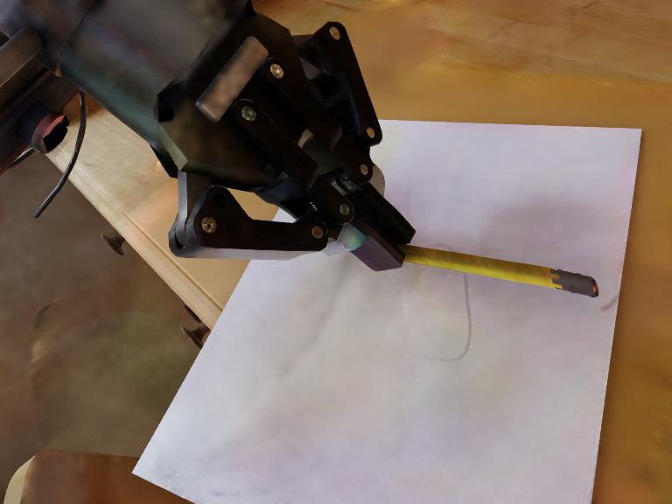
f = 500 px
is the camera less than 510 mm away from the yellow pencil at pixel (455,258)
Yes

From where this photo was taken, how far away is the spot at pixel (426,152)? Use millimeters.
344 mm

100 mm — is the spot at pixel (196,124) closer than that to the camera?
No

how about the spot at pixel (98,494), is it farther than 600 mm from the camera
No

